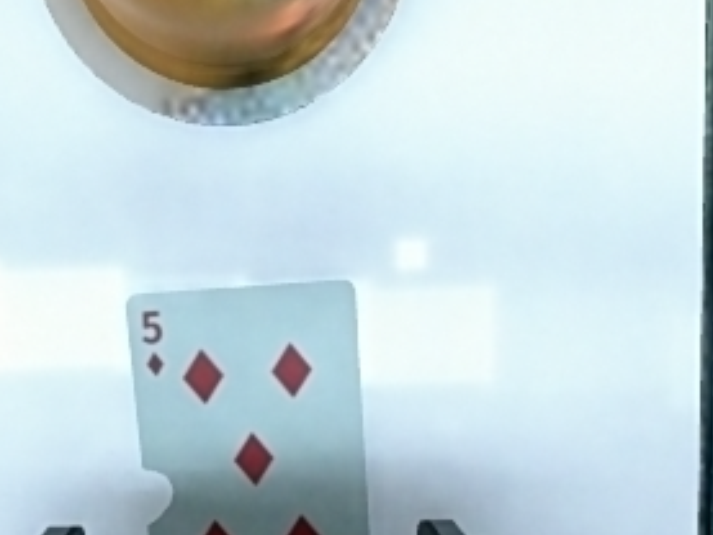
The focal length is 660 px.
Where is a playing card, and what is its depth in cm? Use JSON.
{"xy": [243, 495], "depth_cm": 16.8}
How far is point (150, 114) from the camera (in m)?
0.159
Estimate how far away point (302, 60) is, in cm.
15.5
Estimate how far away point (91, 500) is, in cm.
16.8
